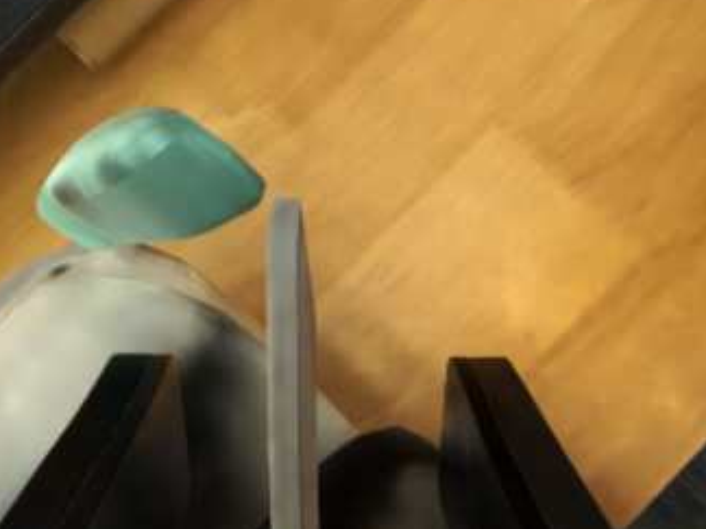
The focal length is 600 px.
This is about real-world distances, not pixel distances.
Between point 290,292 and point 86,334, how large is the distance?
53mm

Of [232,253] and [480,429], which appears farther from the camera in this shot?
[232,253]

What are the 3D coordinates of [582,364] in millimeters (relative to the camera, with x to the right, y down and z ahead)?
(89, 39, 238)

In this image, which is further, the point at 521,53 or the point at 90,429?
the point at 521,53

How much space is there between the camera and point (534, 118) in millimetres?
251

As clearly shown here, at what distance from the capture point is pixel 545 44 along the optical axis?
0.839ft

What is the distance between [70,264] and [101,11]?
0.502ft

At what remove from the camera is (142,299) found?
92 millimetres

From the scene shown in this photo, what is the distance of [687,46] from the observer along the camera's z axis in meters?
0.258

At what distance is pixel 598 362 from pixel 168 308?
194 millimetres

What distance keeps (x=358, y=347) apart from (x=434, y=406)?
0.122ft

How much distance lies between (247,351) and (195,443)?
0.053 feet

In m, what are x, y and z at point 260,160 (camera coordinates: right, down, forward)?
(-0.038, -0.042, 0.244)

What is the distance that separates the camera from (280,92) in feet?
0.816

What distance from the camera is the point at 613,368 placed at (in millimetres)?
238

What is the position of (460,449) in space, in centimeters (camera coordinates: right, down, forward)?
(1.1, 2.0, 6.4)

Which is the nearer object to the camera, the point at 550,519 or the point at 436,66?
the point at 550,519

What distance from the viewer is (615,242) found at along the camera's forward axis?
0.245 m

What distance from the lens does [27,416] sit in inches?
3.31

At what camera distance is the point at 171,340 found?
90mm

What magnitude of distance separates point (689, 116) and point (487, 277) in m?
0.107
